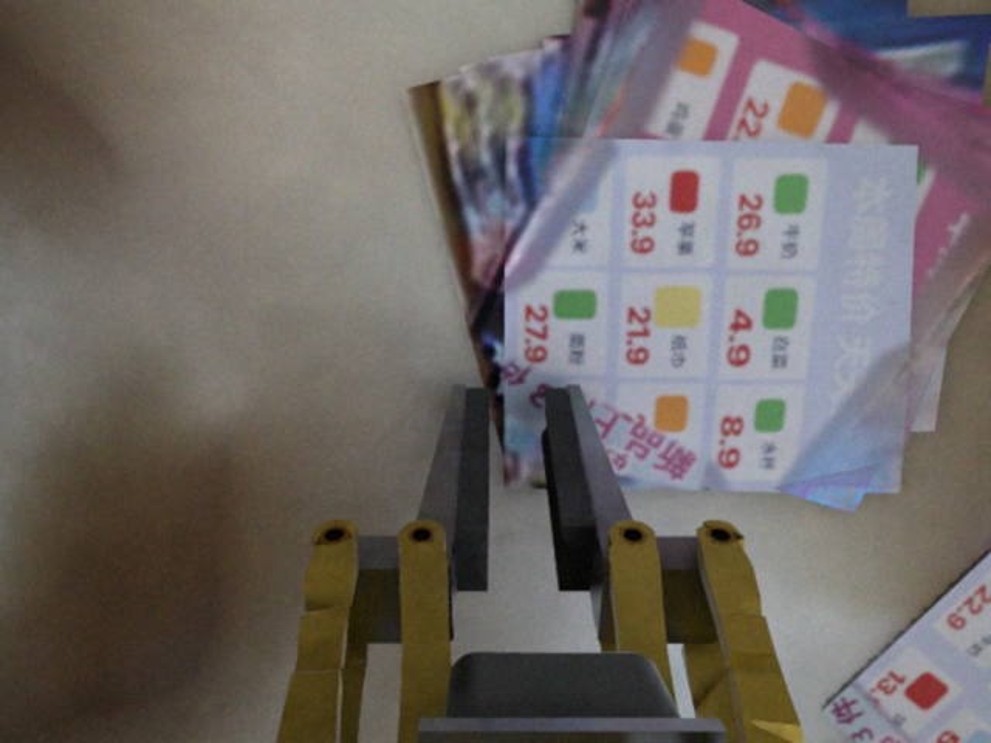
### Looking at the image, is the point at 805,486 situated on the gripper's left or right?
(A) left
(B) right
B

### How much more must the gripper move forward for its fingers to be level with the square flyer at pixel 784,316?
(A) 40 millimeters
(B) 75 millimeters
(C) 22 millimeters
C

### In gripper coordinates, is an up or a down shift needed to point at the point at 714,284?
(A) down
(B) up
B

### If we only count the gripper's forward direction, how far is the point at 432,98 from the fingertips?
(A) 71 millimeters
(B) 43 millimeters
B

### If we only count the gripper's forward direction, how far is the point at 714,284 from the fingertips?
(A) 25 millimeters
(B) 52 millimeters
A

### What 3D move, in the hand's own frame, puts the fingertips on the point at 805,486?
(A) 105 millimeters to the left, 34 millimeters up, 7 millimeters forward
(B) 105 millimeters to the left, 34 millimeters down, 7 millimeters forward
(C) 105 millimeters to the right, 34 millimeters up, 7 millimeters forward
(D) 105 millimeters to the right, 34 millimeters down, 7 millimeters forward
D

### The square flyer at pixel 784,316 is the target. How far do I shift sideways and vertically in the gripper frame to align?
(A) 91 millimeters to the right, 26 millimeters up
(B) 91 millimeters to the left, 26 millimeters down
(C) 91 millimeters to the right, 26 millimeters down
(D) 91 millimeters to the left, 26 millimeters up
A

